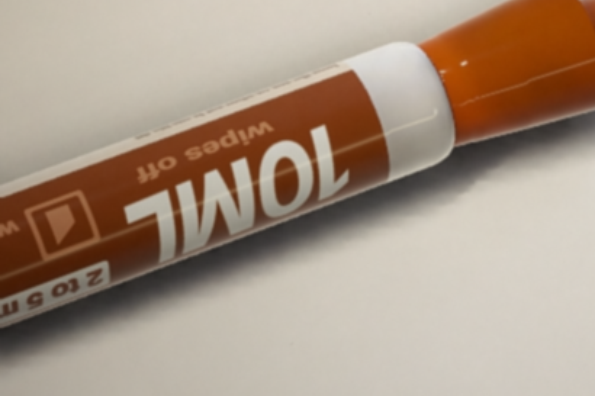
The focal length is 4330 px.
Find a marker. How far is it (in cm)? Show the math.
Location: (221, 170)
Opposite edges: (188, 117), (234, 239)
Size in the image = √((234 − 188)² + (239 − 117)²) = 130 px
Actual size ≈ 1.7 cm
Depth = focal length × actual size / size in the image = 4330 × 1.7 / 130 = 56.6 cm
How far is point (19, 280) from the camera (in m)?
0.555
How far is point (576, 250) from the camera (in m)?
0.587
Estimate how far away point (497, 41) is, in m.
0.579
